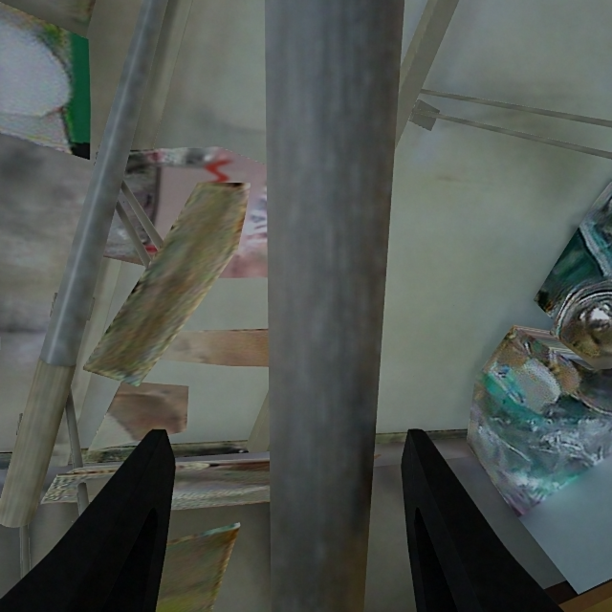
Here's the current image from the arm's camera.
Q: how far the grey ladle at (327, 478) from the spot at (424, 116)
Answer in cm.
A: ~54.5 cm
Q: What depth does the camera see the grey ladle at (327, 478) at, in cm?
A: ~8.6 cm
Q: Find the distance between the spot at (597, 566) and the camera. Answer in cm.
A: ~71.4 cm
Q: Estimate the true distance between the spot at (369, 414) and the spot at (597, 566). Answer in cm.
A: ~83.0 cm
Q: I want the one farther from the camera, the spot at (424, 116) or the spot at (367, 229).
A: the spot at (424, 116)
